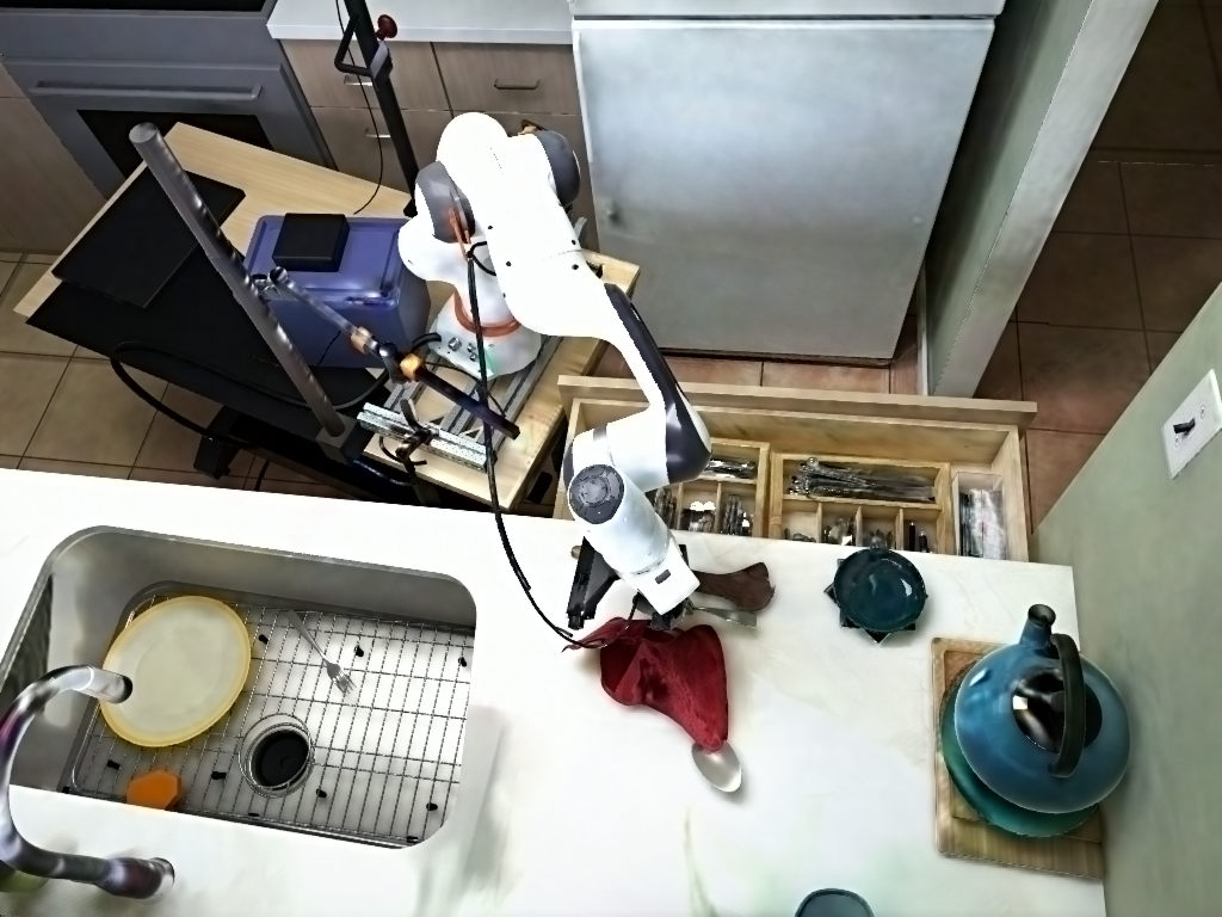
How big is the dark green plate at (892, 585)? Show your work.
Real size: about 13.0 cm
Edges: (832, 590), (925, 590)
Size in the image = 925 - 832 = 93 px
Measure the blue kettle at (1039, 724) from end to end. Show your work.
Real size: about 20.0 cm
Edges: (978, 775), (1103, 672)
Size in the image = sqrt((1103 - 978)^2 + (775 - 672)^2) = 162 px
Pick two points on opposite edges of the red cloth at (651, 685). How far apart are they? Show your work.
Real size: about 17.7 cm
Edges: (601, 685), (726, 685)
Size in the image = 726 - 601 = 125 px
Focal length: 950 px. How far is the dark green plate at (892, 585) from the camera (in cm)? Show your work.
Depth = focal length * real size / size in the image = 950 * 13.0 / 93 = 132.8 cm
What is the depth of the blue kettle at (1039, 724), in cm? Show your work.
Depth = focal length * real size / size in the image = 950 * 20.0 / 162 = 117.3 cm
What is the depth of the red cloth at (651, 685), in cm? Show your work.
Depth = focal length * real size / size in the image = 950 * 17.7 / 125 = 134.5 cm
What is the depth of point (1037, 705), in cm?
112.0
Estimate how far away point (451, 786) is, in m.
1.540
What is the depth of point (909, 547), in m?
1.603
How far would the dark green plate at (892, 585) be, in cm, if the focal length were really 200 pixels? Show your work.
Depth = focal length * real size / size in the image = 200 * 13.0 / 93 = 28.0 cm
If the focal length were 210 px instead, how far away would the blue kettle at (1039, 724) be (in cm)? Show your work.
Depth = focal length * real size / size in the image = 210 * 20.0 / 162 = 25.9 cm
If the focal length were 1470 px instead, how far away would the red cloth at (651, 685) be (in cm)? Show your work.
Depth = focal length * real size / size in the image = 1470 * 17.7 / 125 = 208.2 cm
